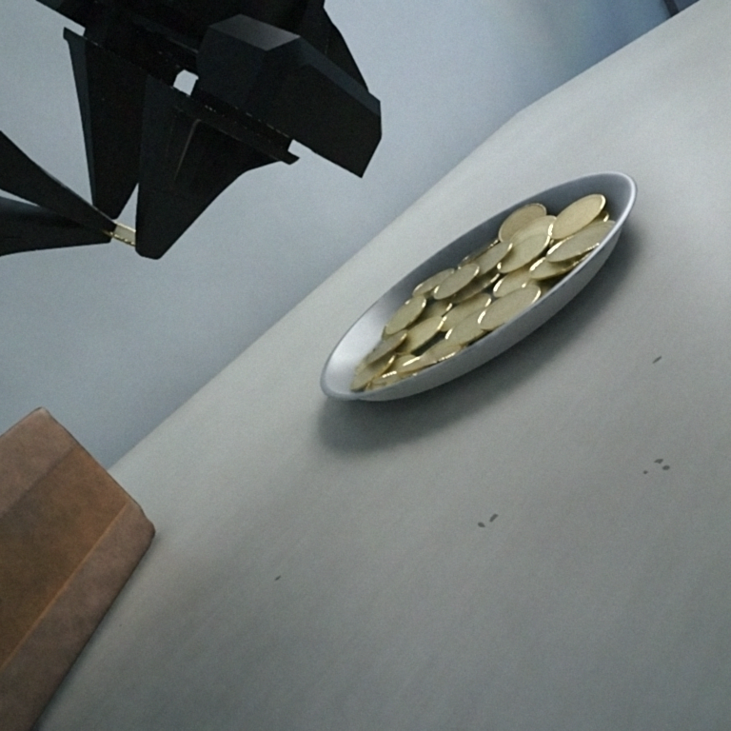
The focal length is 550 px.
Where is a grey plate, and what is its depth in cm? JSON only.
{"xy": [333, 377], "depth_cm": 33.3}
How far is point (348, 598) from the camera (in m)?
0.176
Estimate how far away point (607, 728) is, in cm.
9.9
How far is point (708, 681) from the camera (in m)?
0.095
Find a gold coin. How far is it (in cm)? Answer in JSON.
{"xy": [585, 207], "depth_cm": 30.5}
